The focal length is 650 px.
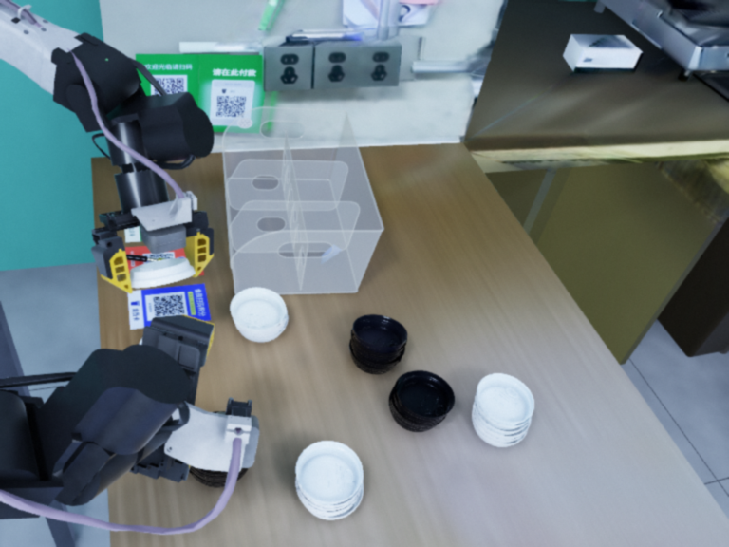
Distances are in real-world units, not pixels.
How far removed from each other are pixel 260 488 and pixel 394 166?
77.7cm

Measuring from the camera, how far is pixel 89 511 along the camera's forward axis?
5.968ft

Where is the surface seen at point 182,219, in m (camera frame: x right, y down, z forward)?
(-0.205, -0.060, 0.737)

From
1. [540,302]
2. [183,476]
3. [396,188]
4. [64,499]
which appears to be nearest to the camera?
[64,499]

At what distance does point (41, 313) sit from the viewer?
2275 millimetres

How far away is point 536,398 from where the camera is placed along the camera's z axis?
1003mm

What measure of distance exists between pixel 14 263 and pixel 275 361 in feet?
5.972

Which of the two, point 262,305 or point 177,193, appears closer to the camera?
point 177,193

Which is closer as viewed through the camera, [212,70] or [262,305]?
[262,305]

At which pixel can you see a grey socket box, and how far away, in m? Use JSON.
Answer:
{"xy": [324, 72], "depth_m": 1.219}

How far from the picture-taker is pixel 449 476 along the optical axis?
882 mm

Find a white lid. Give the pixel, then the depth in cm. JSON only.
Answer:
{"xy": [336, 485], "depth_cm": 80.4}

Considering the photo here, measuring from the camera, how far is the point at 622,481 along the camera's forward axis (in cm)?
92.0

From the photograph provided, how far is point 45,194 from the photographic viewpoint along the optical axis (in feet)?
7.280

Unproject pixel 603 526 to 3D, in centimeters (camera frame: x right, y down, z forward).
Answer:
(31.6, 33.5, 86.6)

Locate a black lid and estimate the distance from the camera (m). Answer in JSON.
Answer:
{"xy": [378, 339], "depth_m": 0.973}

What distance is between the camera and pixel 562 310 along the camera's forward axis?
1.155 meters

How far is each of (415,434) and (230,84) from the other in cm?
71.2

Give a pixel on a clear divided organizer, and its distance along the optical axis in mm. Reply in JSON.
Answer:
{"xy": [307, 215], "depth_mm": 1090}

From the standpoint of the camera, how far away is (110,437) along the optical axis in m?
0.464

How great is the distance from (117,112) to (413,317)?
1.829ft
